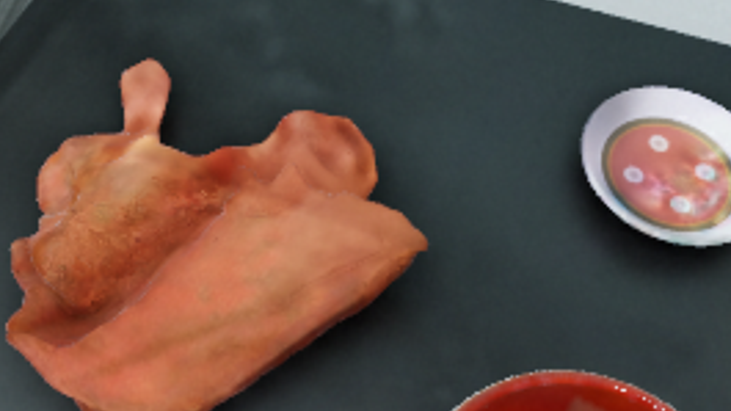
Prompt: Please tell me the depth of the spot at pixel (x=525, y=37) as seen from the camera.
[1] 144 cm
[2] 44 cm
[3] 80 cm
Response: 2

Prompt: distance camera the spot at pixel (x=644, y=42)
[1] 44 cm
[2] 101 cm
[3] 67 cm
[4] 153 cm
Response: 1

Prompt: From this vantage point, how far off is the spot at pixel (x=246, y=238)?
[1] 60 cm
[2] 33 cm
Response: 2

Prompt: Tell me the distance from the viewpoint to the small white dish near (x=671, y=180).
[1] 39 cm
[2] 70 cm
Response: 1

Prompt: Between the orange cloth near (x=144, y=346) and the spot at pixel (x=489, y=404), which is further from where the shot was taken?
[1] the orange cloth near (x=144, y=346)
[2] the spot at pixel (x=489, y=404)
Response: 1

